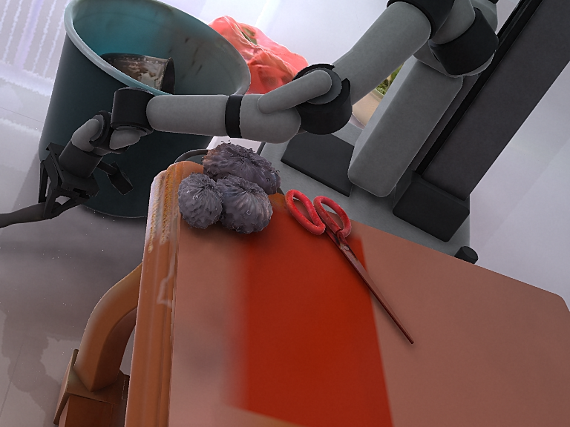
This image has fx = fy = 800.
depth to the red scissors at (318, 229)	0.93 m
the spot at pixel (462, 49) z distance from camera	1.24 m
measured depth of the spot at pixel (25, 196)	1.44 m
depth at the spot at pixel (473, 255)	1.52 m
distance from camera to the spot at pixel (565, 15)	1.34 m
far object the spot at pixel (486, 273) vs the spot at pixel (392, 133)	The spot at pixel (392, 133)
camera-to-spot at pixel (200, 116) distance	1.16 m
